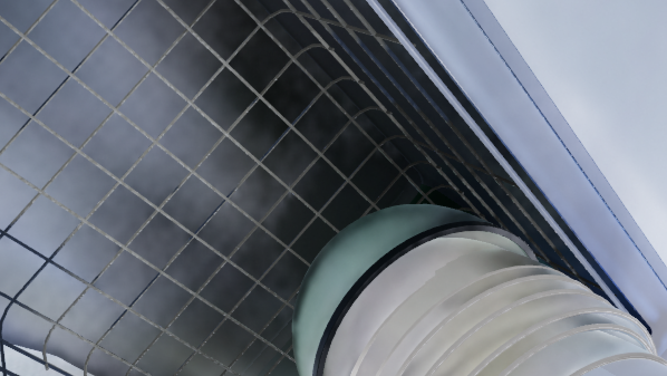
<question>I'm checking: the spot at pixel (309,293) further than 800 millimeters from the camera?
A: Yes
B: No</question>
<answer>B</answer>
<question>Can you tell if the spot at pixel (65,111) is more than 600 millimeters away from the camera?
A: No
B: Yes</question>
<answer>A</answer>
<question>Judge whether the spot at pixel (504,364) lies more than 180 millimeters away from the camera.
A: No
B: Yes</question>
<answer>B</answer>
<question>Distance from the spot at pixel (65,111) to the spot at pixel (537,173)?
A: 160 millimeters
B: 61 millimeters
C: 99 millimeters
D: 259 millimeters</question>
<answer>D</answer>
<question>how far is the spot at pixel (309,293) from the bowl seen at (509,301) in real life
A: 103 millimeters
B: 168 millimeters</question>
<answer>A</answer>
